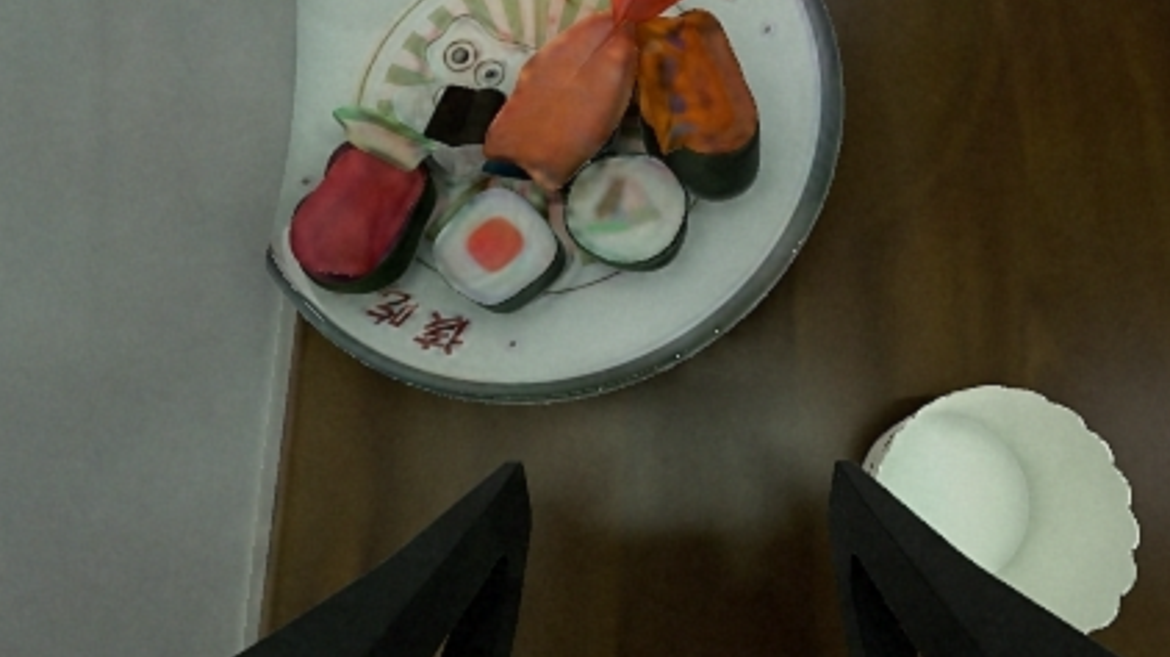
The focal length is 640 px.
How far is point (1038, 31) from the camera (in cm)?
22.1
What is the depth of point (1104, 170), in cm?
21.1
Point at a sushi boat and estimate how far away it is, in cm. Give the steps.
Position in the image: (697, 126)
Endpoints: (674, 17), (717, 202)
Apparent size = √((717 − 674)² + (202 − 17)²) = 190 px
Real size ≈ 5.3 cm
Depth = focal length × real size ÷ apparent size = 640 × 5.3 ÷ 190 = 17.9 cm
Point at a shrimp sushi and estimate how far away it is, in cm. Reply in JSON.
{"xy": [539, 115], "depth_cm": 18.6}
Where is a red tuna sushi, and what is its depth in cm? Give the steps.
Position in the image: (370, 220)
Endpoints: (332, 290), (399, 122)
Apparent size = √((399 − 332)² + (290 − 122)²) = 181 px
Real size ≈ 5.3 cm
Depth = focal length × real size ÷ apparent size = 640 × 5.3 ÷ 181 = 18.7 cm
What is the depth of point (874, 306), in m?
0.206
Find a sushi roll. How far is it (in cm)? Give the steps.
Position in the image: (644, 225)
Endpoints: (626, 153), (626, 270)
Apparent size = 270 − 153 = 117 px
Real size ≈ 3.6 cm
Depth = focal length × real size ÷ apparent size = 640 × 3.6 ÷ 117 = 19.7 cm
